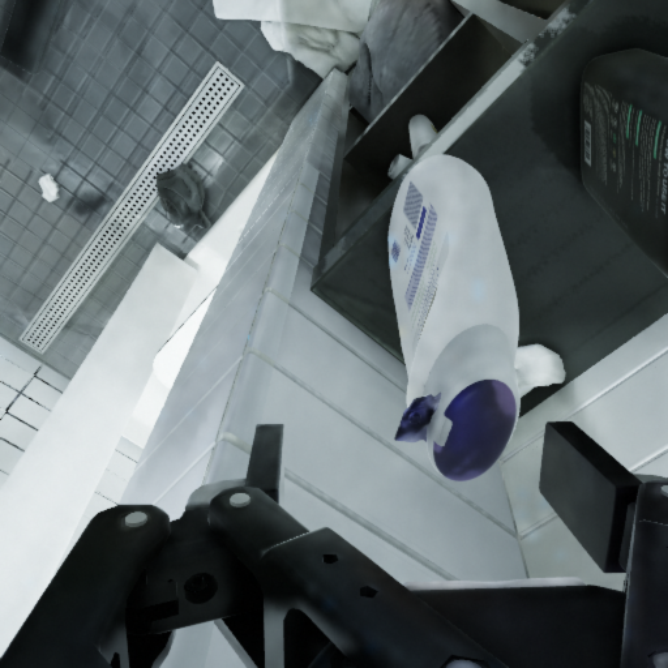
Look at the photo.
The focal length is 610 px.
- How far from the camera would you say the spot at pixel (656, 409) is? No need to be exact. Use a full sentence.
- The camera depth at the spot at pixel (656, 409) is 40 cm.
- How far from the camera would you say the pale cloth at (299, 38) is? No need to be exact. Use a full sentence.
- The camera depth at the pale cloth at (299, 38) is 118 cm.
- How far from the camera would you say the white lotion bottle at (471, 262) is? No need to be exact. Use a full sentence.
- The camera depth at the white lotion bottle at (471, 262) is 25 cm.
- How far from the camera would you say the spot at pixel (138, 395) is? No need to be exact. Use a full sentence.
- The camera depth at the spot at pixel (138, 395) is 106 cm.
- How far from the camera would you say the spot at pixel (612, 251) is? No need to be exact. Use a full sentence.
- The camera depth at the spot at pixel (612, 251) is 42 cm.
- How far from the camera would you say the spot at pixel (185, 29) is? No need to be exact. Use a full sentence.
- The camera depth at the spot at pixel (185, 29) is 120 cm.
